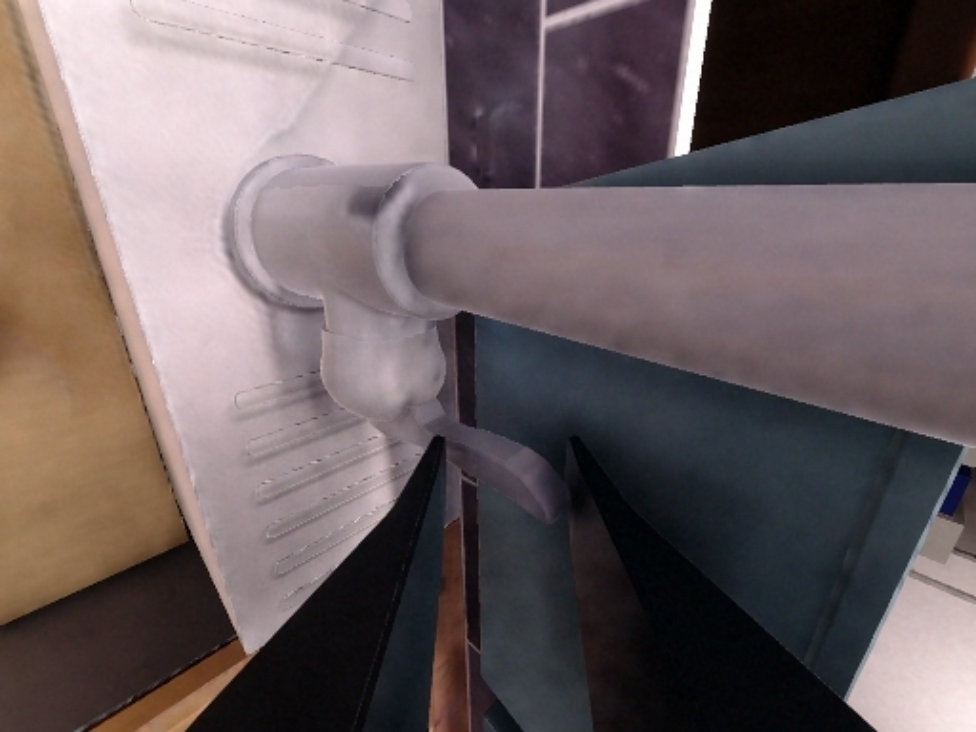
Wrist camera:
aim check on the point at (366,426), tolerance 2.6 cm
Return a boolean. False
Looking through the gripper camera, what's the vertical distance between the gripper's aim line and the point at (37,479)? 5.0 cm down.
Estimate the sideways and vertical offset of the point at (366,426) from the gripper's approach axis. 5.7 cm left, 2.9 cm down.
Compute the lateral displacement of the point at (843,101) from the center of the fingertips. 15.7 cm right.
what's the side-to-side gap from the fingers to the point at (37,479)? 19.8 cm left.
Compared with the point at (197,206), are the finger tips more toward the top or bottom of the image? Bottom.
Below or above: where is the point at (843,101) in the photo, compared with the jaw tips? Above.
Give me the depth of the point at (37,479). 17.9 cm.
